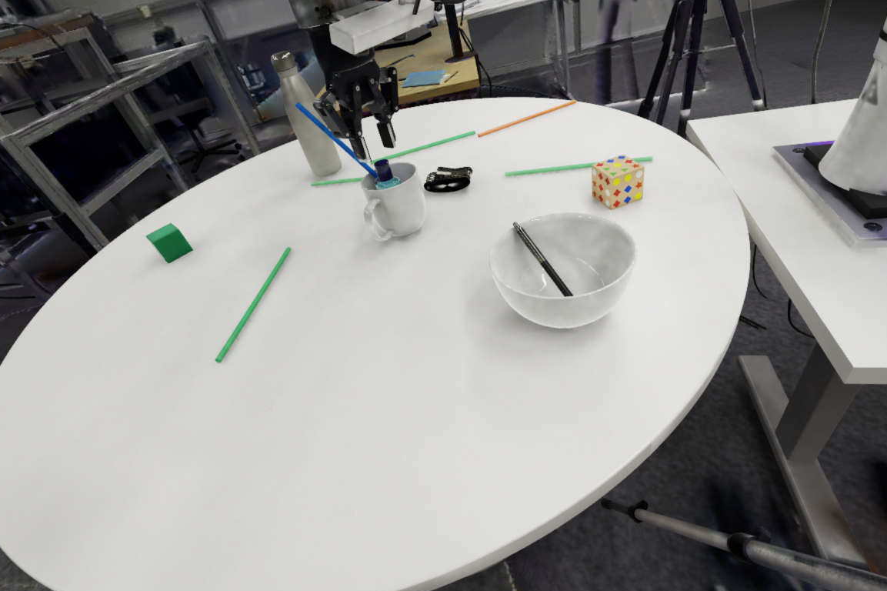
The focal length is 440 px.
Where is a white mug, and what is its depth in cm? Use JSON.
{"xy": [400, 210], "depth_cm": 66.7}
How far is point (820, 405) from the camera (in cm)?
80.5
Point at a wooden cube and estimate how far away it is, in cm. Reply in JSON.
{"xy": [612, 189], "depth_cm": 63.1}
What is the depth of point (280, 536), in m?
0.379
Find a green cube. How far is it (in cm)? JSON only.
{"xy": [163, 238], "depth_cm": 79.8}
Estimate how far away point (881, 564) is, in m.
0.843
